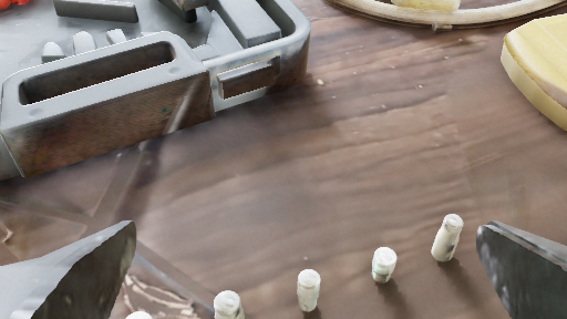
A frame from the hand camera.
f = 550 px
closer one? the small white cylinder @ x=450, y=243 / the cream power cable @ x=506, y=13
small white cylinder
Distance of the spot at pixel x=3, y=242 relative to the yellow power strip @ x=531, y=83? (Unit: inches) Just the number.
10.1
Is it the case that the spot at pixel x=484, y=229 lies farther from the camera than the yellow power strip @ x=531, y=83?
No.
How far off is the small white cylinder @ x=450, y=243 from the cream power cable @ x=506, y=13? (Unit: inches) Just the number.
7.1
